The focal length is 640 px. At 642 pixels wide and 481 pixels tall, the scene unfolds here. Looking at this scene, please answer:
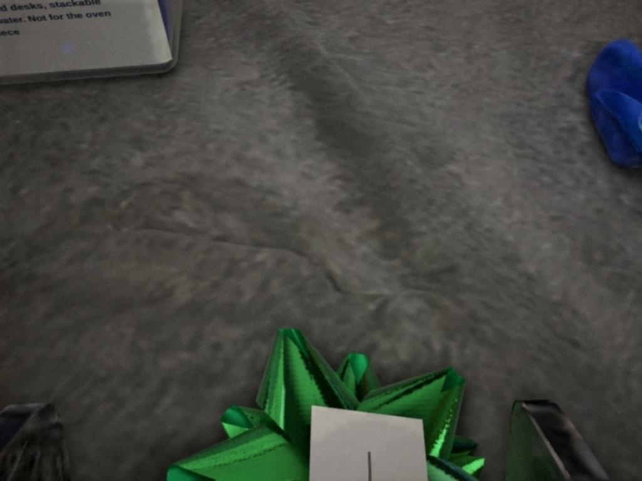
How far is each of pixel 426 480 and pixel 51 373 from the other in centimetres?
8.4

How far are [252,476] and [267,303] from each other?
4.8 cm

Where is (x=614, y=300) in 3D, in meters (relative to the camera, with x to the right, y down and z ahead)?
(0.067, 0.014, 0.146)

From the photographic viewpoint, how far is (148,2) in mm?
180

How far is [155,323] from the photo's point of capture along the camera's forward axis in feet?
0.482

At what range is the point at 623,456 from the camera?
0.120 m

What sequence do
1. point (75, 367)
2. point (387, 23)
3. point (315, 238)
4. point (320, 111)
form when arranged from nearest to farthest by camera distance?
point (75, 367) → point (315, 238) → point (320, 111) → point (387, 23)

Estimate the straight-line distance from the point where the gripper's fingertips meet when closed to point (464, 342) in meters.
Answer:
0.045

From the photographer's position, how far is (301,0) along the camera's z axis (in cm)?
23.6

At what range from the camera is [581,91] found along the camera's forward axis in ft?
0.645

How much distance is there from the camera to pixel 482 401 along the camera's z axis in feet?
0.422

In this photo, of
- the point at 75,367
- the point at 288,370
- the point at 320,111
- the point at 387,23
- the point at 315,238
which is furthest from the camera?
the point at 387,23

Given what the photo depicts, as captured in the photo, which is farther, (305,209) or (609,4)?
(609,4)

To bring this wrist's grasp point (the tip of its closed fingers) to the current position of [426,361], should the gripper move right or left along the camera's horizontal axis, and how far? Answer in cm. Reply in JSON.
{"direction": "right", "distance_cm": 2.8}

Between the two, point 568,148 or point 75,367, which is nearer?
point 75,367

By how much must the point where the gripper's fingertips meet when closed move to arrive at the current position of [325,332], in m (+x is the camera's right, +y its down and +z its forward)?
(0.007, -0.014, 0.031)

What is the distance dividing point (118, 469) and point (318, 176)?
3.50 inches

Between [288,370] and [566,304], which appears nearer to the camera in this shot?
[288,370]

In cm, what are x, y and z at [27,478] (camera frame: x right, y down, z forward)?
(-4.3, 3.5, 9.4)

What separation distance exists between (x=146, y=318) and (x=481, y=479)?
0.263 feet

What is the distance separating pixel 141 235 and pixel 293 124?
0.184 feet

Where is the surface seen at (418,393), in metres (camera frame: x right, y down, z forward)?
(0.018, 0.029, 0.121)

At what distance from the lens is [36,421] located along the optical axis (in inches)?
3.86

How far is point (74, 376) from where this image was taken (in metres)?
0.139

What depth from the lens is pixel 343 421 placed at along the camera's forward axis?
0.109 metres
